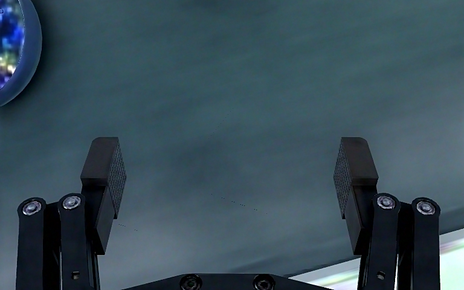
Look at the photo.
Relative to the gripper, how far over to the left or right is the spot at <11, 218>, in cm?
9.6 cm left or so.

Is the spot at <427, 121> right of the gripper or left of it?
right

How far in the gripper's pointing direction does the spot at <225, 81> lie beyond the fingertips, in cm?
6.2 cm more.

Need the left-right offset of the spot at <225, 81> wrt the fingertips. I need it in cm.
My estimate is 0.2 cm left.

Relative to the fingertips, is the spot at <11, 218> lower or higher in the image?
In the image, the spot at <11, 218> appears lower than the fingertips.

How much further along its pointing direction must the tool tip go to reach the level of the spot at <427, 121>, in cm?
5.1 cm from the fingertips.

